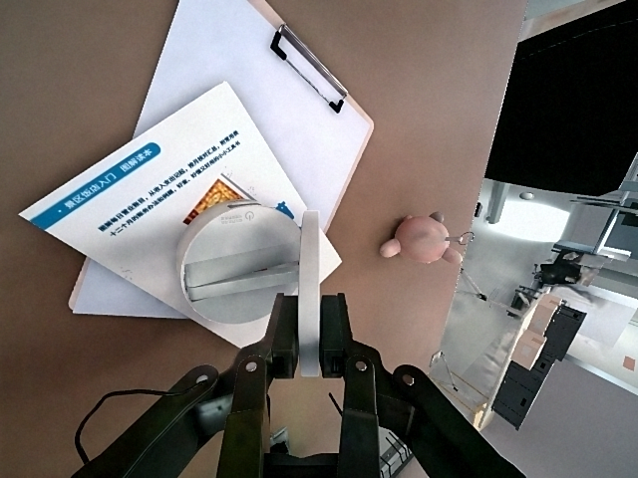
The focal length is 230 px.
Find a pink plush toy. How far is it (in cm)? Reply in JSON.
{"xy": [428, 238], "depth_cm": 35.3}
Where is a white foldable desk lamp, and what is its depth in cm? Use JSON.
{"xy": [228, 249], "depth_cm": 19.2}
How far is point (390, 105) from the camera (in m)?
0.320
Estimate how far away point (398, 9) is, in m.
0.281
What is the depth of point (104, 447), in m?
0.238
